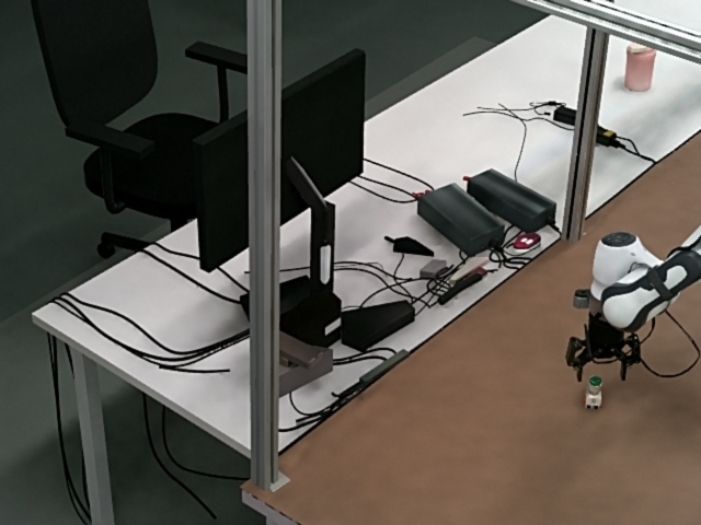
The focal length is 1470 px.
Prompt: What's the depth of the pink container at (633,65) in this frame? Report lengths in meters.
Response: around 4.27 meters

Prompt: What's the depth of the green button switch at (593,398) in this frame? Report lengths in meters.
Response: around 3.10 meters

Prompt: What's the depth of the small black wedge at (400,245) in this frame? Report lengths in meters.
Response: around 3.61 meters

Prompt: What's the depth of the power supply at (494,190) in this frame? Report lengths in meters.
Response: around 3.74 meters

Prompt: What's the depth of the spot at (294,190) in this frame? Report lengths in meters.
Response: around 3.16 meters

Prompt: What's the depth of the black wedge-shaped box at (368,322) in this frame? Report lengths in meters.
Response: around 3.31 meters

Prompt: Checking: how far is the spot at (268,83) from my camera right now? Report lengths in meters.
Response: around 2.38 meters

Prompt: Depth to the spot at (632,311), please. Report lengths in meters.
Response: around 2.78 meters

